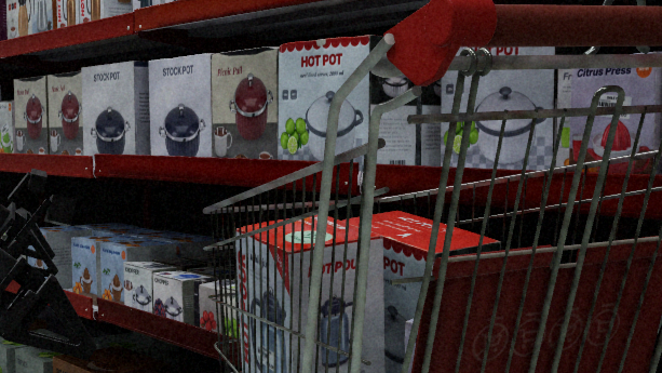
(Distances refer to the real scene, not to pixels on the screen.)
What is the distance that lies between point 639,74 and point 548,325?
1.214 ft

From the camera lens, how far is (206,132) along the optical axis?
1877mm

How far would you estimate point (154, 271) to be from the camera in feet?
6.58

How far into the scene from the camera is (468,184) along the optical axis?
128.7 cm

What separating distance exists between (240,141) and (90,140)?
1.958 ft

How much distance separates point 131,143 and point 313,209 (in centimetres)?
125.9

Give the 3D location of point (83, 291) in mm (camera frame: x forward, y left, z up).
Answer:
(2285, 584, -247)

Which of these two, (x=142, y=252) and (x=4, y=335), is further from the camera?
(x=142, y=252)

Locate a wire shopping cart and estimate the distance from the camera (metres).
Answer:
[562,346], 0.905 metres

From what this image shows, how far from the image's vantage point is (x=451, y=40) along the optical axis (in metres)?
0.61

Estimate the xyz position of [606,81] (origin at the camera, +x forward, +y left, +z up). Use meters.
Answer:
(1.166, -0.315, 0.120)

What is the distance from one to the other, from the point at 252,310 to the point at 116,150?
1006mm

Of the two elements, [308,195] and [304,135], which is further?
[308,195]

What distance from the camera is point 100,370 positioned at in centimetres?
236.5

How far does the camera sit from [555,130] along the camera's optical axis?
1400 millimetres

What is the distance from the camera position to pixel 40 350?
2657mm

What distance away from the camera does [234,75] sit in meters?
1.76

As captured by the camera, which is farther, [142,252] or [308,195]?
[308,195]
